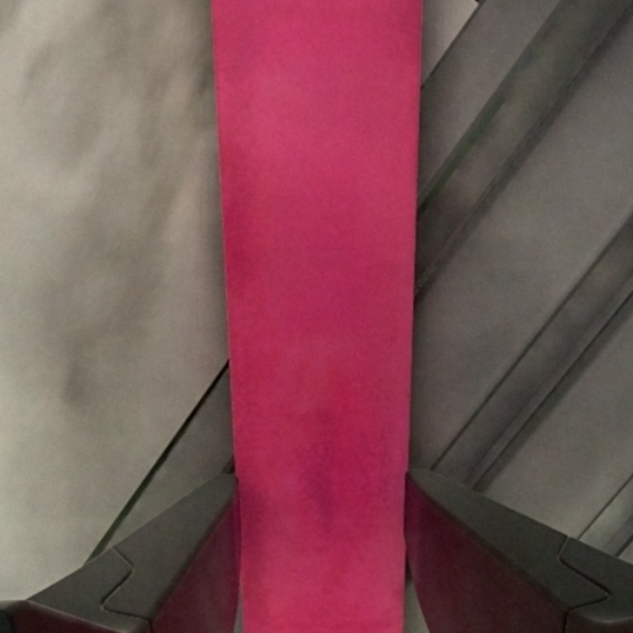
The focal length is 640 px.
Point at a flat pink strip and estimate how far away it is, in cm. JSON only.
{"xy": [338, 264], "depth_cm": 9.5}
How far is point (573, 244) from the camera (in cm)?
10.5
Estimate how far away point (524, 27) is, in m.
0.10
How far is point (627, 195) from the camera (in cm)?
10.3
